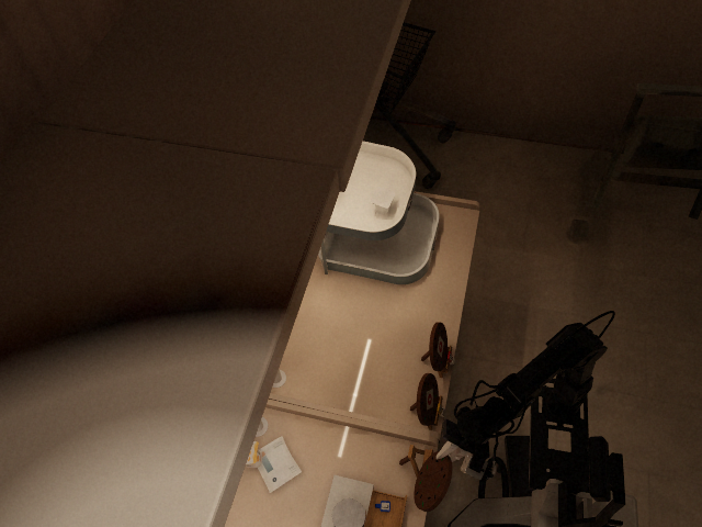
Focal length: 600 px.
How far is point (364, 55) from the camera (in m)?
0.964
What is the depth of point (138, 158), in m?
0.851
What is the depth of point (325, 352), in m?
1.783
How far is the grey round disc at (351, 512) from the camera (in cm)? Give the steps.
Real size ~ 7.5 cm
Endpoints: (332, 512), (365, 512)
Size in the image = 365 - 332 = 33 px
Distance from the camera = focal length * real size / size in the image = 600 * 7.5 / 33 = 136.4 cm
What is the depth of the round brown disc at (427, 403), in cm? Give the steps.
Real size ~ 13.7 cm
Endpoints: (427, 373), (427, 425)
Size in the image = 425 - 373 = 52 px
Distance from the camera = focal length * real size / size in the image = 600 * 13.7 / 52 = 158.1 cm
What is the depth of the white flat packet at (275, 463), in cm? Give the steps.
Real size ~ 11.8 cm
Endpoints: (265, 445), (286, 482)
Size in the image = sqrt((286 - 265)**2 + (482 - 445)**2) = 43 px
Distance from the camera = focal length * real size / size in the image = 600 * 11.8 / 43 = 164.7 cm
